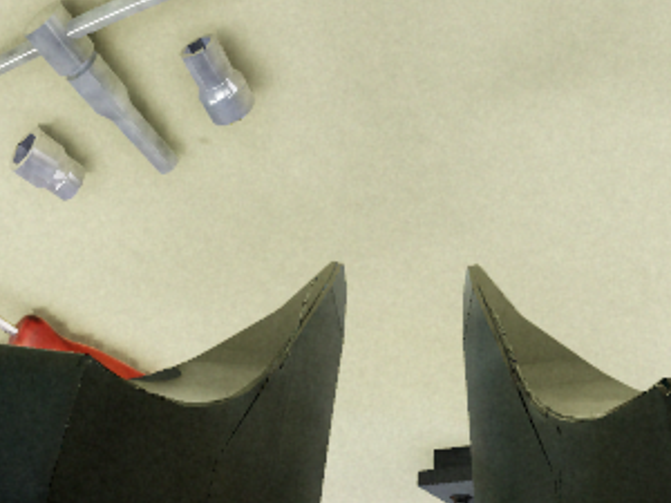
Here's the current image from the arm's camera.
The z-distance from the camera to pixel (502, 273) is 25.3 centimeters.
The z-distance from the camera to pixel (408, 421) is 38.7 centimeters.
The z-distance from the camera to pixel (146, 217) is 25.0 centimeters.
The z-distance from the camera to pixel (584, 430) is 5.1 centimeters.
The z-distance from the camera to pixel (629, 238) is 22.6 centimeters.
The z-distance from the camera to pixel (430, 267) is 25.5 centimeters.
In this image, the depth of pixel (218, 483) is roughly 6.7 centimeters.
